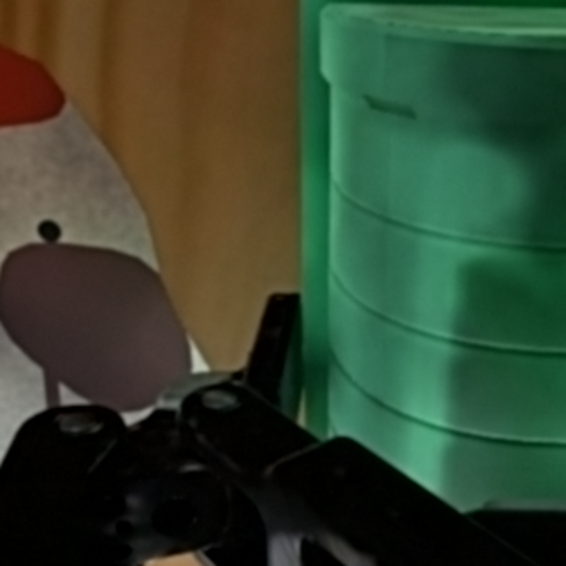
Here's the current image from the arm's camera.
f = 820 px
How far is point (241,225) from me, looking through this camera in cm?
around 21.7 centimeters
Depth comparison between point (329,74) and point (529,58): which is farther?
point (329,74)
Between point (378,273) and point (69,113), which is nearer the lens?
point (378,273)
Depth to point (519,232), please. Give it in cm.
around 9.8 centimeters
